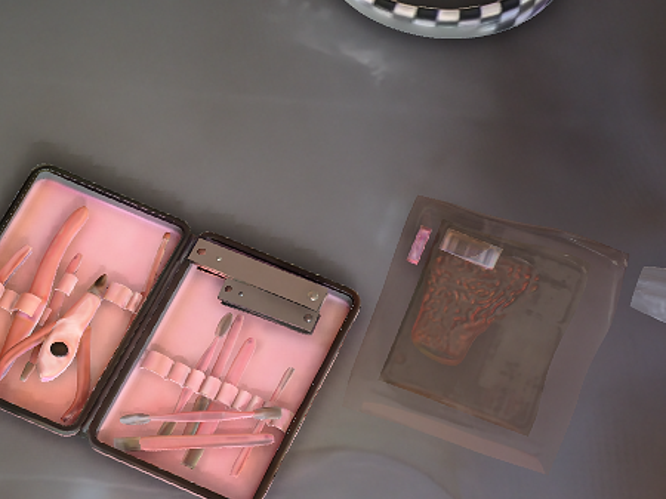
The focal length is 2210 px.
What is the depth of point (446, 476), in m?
1.188
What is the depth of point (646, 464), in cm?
119.3
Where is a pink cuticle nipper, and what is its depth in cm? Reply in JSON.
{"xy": [67, 344], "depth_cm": 121.4}
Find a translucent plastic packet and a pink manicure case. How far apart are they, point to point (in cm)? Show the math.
Translucent plastic packet: at (512, 364), depth ≈ 121.7 cm
Pink manicure case: at (163, 359), depth ≈ 121.3 cm
Offset in the image plane ≈ 19.2 cm
Depth offset = 121.7 − 121.3 = 0.4 cm
Straight-line distance = √(offset in the image plane² + depth offset²) = √(19.2² + 0.4²) = 19.2 cm
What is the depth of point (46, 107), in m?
1.309
